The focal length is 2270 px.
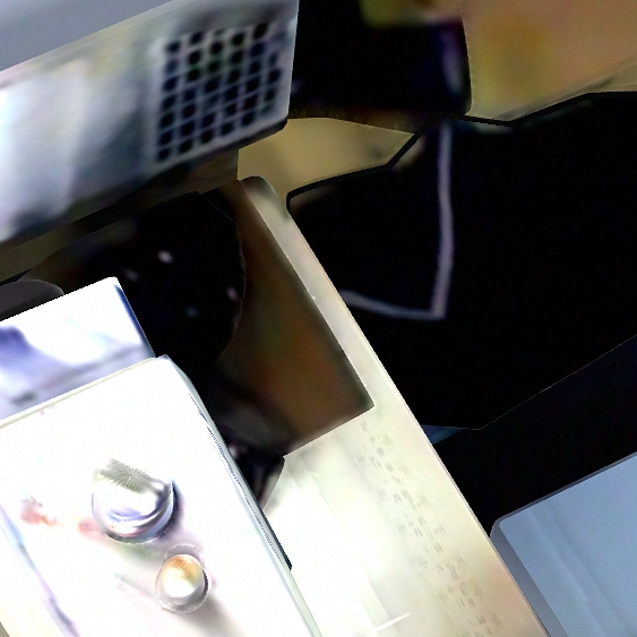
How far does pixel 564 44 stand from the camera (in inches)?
66.84

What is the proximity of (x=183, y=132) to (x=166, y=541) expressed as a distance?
1.319ft

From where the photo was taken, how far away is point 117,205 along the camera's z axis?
149.0 centimetres

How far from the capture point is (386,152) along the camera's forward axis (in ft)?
5.40

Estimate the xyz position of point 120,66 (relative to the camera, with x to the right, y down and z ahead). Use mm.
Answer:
(-116, -148, 1327)

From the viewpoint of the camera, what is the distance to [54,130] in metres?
1.35

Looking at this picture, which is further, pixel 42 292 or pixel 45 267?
pixel 45 267

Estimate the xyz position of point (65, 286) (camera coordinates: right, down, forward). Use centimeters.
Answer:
(-15.7, -2.0, 140.2)

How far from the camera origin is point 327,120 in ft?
5.43

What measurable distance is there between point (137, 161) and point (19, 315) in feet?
0.97

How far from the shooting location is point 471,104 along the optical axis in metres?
1.67

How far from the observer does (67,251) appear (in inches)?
55.71

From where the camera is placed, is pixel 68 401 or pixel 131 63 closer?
pixel 68 401

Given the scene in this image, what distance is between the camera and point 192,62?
1.37 metres

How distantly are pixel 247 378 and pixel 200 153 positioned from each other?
160 mm

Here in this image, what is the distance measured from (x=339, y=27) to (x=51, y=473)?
0.65 metres

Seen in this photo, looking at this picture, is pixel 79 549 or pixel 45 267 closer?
pixel 79 549
